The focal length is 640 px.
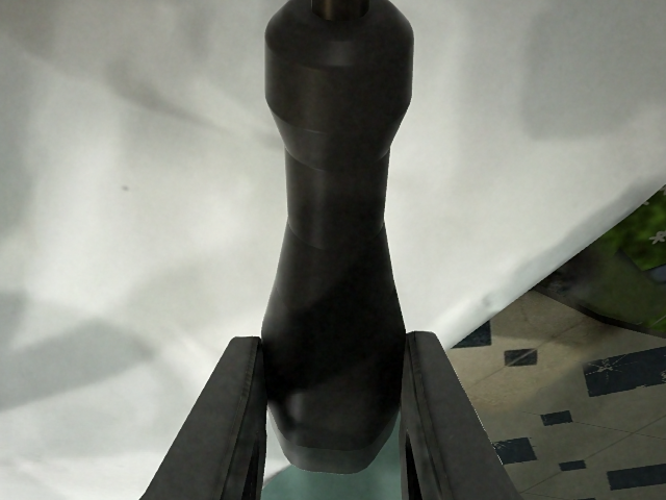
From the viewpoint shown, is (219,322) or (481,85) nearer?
(481,85)

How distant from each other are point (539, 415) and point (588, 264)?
46.8 centimetres

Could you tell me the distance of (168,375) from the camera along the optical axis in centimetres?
26.7

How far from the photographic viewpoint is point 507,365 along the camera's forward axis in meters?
1.13

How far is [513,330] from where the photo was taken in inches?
41.30

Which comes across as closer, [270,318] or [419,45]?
[270,318]

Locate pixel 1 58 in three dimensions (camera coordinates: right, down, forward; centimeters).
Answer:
(-7.8, -4.5, 15.1)

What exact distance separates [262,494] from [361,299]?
2.221 feet

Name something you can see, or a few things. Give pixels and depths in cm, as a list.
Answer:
- black handled screwdriver (340, 89): 6.1 cm

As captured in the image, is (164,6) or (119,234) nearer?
(164,6)

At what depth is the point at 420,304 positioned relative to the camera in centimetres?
22.6

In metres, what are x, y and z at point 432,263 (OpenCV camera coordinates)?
(0.032, 0.004, 0.208)

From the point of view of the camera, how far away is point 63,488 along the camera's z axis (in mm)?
368

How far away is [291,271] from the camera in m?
0.09

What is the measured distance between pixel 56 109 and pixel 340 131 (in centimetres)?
12.3

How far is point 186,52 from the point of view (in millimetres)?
149

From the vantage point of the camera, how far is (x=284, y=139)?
0.231 feet

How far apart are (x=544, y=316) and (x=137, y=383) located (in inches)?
33.74
